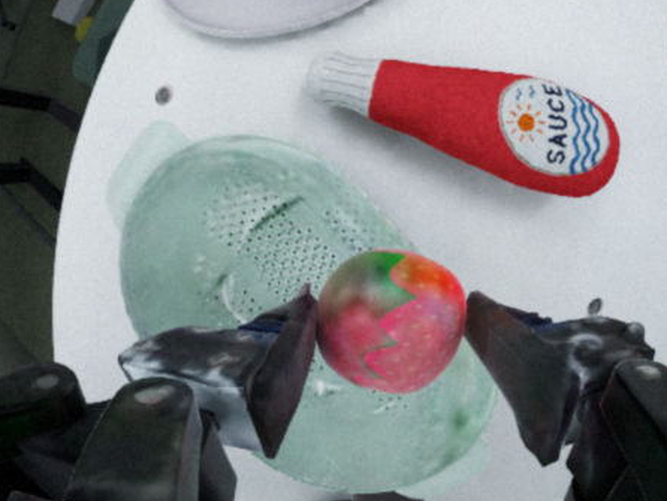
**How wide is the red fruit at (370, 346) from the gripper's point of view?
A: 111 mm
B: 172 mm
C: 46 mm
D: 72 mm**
C

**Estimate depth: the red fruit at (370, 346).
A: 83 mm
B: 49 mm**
A

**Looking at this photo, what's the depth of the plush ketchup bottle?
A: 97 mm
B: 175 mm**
B

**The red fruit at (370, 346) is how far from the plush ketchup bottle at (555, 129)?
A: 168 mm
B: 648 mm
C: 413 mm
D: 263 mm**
A

